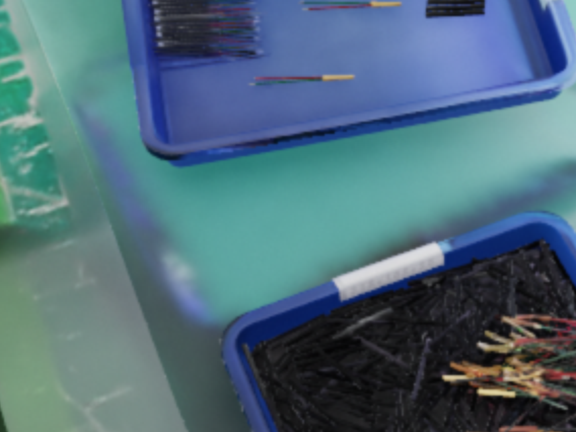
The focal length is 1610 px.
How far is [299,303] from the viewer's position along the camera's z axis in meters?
0.712

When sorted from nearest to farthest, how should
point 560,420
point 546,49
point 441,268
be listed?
point 560,420, point 441,268, point 546,49

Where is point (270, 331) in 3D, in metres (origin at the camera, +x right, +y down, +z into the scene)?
(-0.008, 0.051, 0.716)

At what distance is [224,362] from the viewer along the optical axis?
2.297 feet

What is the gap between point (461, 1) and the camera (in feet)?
2.717

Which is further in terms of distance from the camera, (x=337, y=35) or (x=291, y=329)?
(x=337, y=35)

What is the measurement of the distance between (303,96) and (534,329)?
181 mm

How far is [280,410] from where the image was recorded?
69.2 centimetres

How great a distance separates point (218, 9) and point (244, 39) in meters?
0.027

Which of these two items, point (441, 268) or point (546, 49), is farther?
point (546, 49)

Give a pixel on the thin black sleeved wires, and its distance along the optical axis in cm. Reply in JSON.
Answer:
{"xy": [191, 45], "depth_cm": 82.4}

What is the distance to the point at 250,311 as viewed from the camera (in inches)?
28.05

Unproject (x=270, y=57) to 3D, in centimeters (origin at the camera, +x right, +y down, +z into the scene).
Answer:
(-0.9, -8.1, 82.2)

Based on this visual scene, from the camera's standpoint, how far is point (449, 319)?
70.2cm

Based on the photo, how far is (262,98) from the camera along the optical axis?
0.807 metres

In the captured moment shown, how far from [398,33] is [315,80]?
5.2 centimetres

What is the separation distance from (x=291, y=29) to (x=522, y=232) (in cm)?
18.0

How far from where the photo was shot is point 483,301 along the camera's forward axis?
0.709 meters
